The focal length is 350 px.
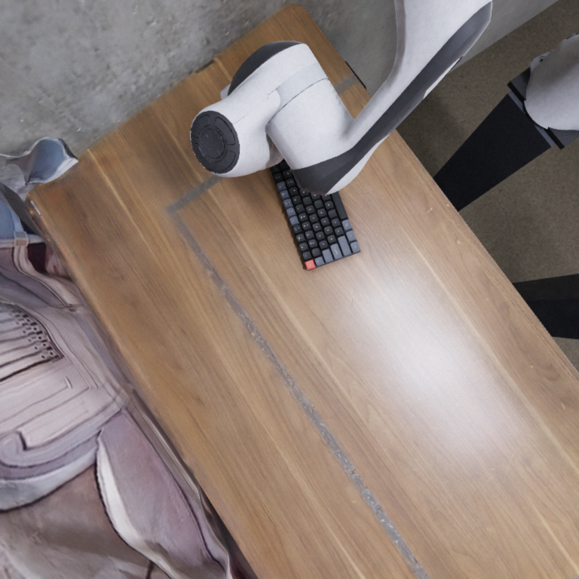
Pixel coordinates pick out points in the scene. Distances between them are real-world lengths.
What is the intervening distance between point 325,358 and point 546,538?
52.5 cm

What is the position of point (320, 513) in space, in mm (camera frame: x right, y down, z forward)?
(60, 439, 681)

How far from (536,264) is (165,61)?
5.226 feet

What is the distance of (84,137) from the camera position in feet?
2.488

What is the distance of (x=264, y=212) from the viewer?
726 mm

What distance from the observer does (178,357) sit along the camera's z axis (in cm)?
72.1

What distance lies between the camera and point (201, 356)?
71.8 cm

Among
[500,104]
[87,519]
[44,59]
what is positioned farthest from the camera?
[500,104]

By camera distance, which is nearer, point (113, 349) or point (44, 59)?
point (44, 59)

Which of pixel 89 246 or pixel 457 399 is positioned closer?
pixel 457 399

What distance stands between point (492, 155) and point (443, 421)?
0.641 m

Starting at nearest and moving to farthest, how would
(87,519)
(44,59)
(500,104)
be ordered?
1. (87,519)
2. (44,59)
3. (500,104)

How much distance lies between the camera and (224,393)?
0.709 meters

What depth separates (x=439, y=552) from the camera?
0.660 m

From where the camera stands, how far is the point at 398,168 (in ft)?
2.332

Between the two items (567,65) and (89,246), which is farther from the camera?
(89,246)

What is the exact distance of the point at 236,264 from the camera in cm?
72.4

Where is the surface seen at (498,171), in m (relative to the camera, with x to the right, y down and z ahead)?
(0.522, -0.295, 0.866)

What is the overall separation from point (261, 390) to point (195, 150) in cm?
47.3

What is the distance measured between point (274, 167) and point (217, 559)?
0.672 meters

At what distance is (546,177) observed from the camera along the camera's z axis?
5.018 feet

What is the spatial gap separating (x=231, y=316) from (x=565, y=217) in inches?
62.56

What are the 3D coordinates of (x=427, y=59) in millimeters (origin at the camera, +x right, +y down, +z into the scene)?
(115, -191, 289)
